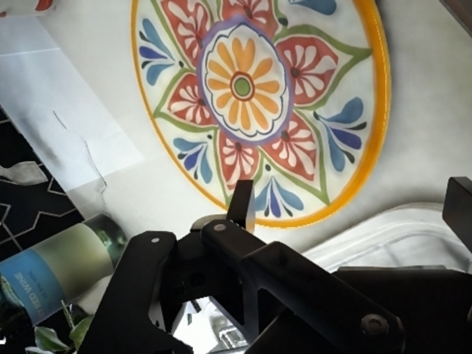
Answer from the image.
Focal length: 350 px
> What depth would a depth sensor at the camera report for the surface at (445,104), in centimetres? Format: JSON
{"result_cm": 21.8}
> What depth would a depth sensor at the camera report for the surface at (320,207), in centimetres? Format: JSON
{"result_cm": 28.8}
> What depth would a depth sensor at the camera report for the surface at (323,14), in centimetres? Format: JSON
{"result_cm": 22.7}
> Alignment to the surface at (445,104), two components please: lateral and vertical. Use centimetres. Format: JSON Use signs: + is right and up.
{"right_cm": 7.2, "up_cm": 2.4}
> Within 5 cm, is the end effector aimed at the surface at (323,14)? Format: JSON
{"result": false}
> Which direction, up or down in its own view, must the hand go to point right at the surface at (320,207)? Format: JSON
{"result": "down"}
